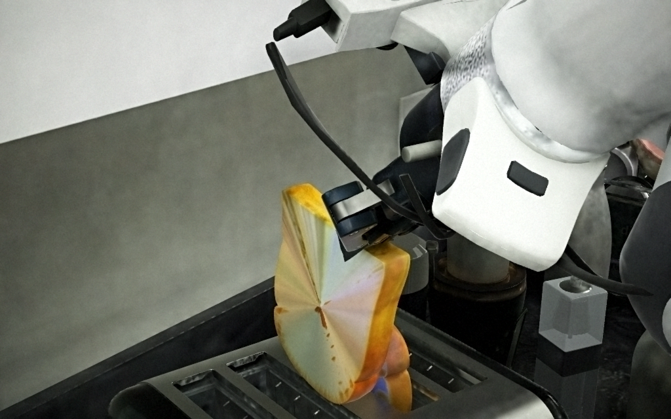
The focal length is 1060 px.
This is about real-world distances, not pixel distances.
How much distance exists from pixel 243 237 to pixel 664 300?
29.28 inches

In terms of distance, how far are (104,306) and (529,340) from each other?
53.1 cm

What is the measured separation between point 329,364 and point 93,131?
336 mm

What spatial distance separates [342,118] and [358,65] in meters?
0.06

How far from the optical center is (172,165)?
1009 millimetres

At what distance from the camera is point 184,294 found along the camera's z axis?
3.495 feet

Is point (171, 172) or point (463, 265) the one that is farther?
point (463, 265)

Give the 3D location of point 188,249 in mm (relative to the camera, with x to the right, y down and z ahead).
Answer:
(-147, 40, 1054)

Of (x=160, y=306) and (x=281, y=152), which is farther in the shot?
(x=281, y=152)

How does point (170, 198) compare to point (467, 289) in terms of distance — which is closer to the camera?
point (170, 198)

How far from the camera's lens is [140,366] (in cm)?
101.0

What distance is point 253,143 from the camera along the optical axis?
1.10 meters

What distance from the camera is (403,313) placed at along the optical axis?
90.8 cm

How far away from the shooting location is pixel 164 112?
98.4 cm

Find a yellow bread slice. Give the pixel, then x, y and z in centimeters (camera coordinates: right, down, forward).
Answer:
(335, 298), at (0.0, 5.9, 70.0)

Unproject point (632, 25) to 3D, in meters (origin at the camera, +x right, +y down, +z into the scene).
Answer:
(0.119, -0.074, 0.423)

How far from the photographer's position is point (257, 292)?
113.4 centimetres

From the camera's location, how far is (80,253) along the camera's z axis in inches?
37.06
